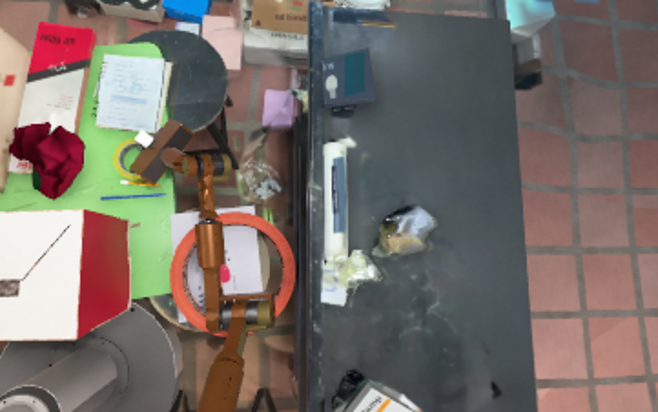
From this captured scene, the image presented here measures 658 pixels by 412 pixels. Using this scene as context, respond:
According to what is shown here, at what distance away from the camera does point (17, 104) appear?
4.092 feet

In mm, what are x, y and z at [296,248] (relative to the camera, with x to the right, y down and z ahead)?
(-116, 155, 1843)

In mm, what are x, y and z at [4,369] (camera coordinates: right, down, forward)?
(-993, 497, 1580)

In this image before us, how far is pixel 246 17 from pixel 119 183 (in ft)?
3.20

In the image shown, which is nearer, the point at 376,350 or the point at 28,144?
the point at 376,350

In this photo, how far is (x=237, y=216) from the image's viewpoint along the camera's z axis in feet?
3.86

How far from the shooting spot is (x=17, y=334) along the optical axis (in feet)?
3.25

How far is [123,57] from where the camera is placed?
1.31 m

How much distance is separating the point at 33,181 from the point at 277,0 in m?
1.09

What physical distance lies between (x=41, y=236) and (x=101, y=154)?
14.26 inches

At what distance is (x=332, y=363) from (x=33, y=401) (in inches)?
28.58

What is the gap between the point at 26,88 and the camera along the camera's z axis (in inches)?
49.41

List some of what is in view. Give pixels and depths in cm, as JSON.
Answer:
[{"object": "spiral notebook", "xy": [130, 101], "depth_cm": 130.6}]

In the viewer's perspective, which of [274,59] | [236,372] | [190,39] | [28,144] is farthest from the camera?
[274,59]

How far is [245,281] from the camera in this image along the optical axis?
124.4 cm

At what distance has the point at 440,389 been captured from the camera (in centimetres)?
98.2

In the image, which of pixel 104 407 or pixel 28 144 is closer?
pixel 28 144

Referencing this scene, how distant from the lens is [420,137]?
1.03 metres
